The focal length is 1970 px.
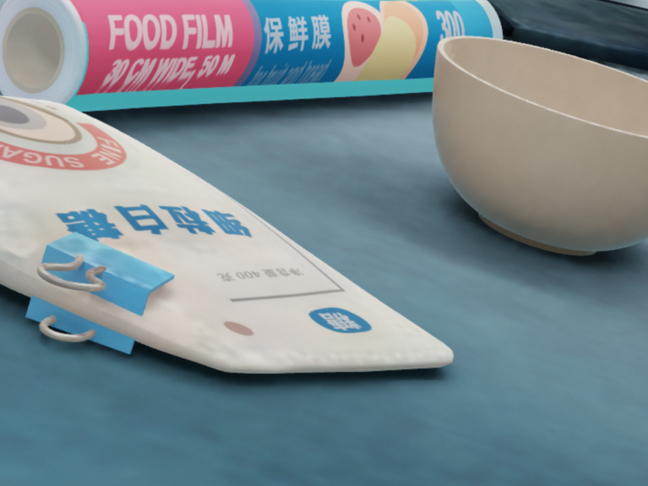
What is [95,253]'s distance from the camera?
55.9cm

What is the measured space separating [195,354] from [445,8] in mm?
419

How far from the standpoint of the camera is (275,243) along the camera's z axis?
62.2cm

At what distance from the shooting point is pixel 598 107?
822mm

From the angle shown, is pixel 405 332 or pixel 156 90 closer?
pixel 405 332

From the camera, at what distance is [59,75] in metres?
0.727

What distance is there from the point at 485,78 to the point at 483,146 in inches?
3.33

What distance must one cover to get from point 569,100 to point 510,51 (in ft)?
0.109

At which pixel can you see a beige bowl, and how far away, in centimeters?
[505,153], 72.6 centimeters

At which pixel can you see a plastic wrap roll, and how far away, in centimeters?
(340, 31), 85.4 centimeters

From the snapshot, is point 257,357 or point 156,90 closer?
point 257,357

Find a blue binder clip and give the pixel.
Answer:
[83, 262]

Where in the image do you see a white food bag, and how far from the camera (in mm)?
(80, 171), 598 mm

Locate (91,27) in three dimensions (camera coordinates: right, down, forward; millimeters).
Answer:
(-86, -80, 725)

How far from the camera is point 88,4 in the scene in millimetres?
730

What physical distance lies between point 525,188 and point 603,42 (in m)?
0.451

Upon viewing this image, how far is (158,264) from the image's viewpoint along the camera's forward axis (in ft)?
1.884

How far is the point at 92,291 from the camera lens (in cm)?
53.1

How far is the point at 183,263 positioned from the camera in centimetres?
58.1

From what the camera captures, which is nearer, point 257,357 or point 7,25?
point 257,357

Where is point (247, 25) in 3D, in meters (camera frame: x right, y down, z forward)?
(-0.031, -0.089, 0.803)
